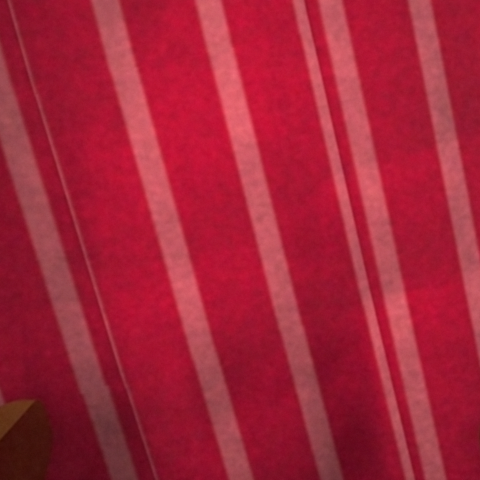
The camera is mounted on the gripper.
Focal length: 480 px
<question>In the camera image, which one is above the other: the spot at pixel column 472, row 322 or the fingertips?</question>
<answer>The spot at pixel column 472, row 322 appears above the fingertips in the camera image.</answer>
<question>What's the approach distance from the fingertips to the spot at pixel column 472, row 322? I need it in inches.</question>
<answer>1.8 in in the pointing direction.</answer>
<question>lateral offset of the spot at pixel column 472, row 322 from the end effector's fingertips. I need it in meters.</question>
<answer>It's 0.065 m right.</answer>
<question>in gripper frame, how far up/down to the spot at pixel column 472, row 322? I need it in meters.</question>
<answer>It's 0.014 m down in the gripper's frame.</answer>
